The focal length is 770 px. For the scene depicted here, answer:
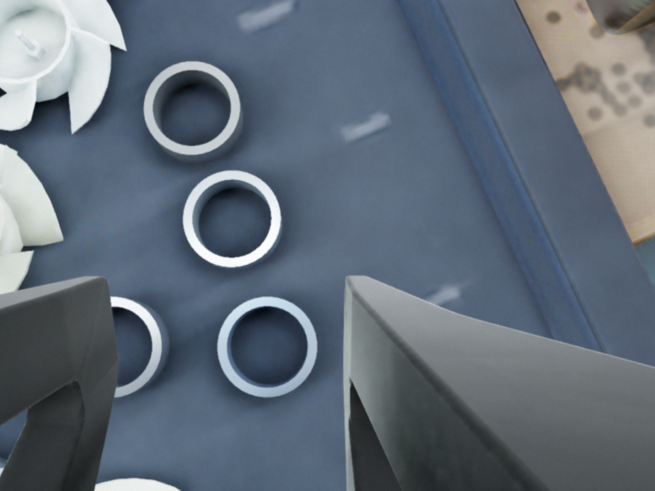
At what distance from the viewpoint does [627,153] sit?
21.6 centimetres

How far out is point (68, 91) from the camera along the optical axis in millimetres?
193

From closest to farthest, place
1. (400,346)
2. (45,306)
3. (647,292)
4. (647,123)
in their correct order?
1. (400,346)
2. (45,306)
3. (647,292)
4. (647,123)

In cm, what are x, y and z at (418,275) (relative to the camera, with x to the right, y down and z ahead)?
(2.3, 0.8, 19.6)

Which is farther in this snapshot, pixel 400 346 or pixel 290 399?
pixel 290 399

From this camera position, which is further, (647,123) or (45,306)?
(647,123)

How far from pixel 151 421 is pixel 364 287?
4.98 inches

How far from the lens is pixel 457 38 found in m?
0.191

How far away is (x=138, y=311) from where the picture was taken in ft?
0.594

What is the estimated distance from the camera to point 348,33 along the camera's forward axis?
7.98 inches

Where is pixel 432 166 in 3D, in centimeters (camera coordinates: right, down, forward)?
(2.7, -2.1, 20.0)

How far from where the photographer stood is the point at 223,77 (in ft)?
0.620

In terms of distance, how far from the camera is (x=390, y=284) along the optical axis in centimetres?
19.6

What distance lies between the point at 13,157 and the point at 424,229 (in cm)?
10.1

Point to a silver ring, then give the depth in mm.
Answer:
[162, 86], 190 mm

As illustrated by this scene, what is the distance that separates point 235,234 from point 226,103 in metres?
0.035

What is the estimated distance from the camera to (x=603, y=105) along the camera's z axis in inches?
8.57

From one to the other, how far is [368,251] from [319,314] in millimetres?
20
